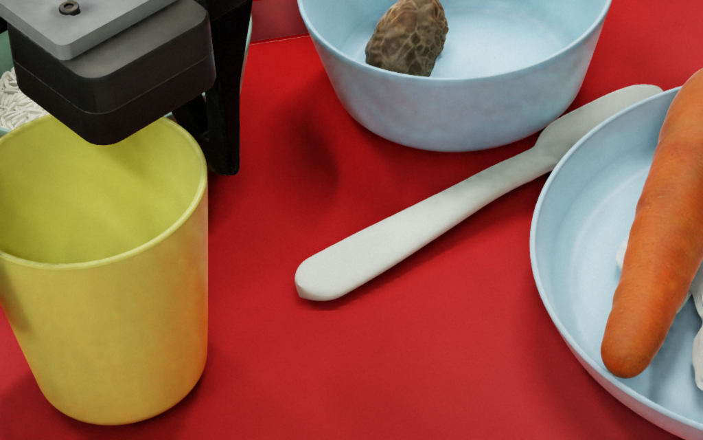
Question: From where the camera sits, does the white spoon at 349,267 lie nearer than point 95,120? Yes or no?
Answer: no

Question: So how far is the white spoon at 349,267 from point 95,120?
Answer: 19.0 cm

Question: Is point 509,406 nearer to the point the photo was taken from than point 199,41? Yes or no?
Answer: no

